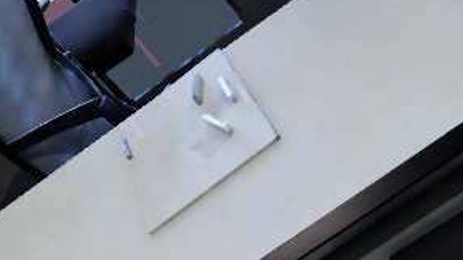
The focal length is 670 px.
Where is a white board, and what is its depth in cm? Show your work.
Position in the image: (169, 166)
Endpoints: (134, 179), (250, 93)
Size in pixels = √((250 − 134)² + (179 − 93)²) = 144 px
Physical size ≈ 19.2 cm
Depth = focal length × physical size ÷ size in pixels = 670 × 19.2 ÷ 144 = 89.3 cm
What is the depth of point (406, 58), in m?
0.727
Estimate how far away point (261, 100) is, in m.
0.849
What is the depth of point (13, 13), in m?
1.489
